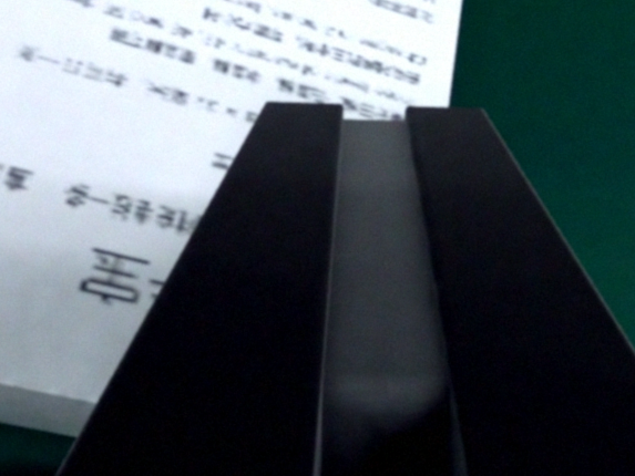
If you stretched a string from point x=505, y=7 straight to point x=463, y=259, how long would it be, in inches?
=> 6.5 inches
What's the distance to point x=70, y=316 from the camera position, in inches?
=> 3.7 inches
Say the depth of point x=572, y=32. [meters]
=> 0.190 meters
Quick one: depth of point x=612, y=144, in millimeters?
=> 180 millimeters
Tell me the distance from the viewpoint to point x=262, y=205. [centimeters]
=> 4.4 centimeters
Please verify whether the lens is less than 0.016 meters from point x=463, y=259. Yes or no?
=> no
